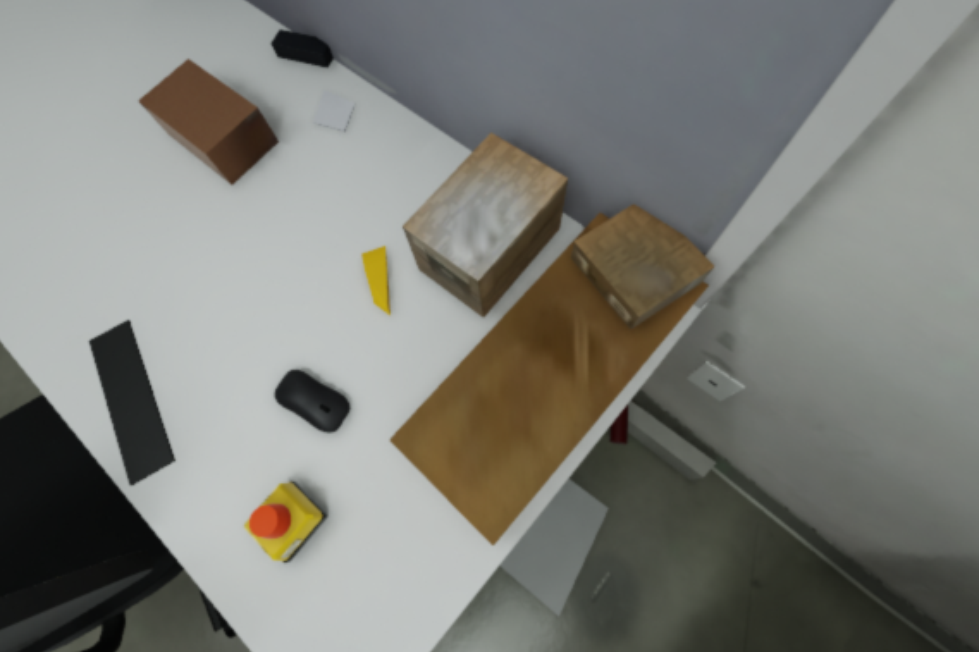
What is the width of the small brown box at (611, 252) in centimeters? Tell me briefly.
Around 12.6 cm across.
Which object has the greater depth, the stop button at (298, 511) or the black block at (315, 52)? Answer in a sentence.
The black block is further.
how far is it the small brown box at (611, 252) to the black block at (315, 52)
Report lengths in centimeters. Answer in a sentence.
That's roughly 70.7 cm.
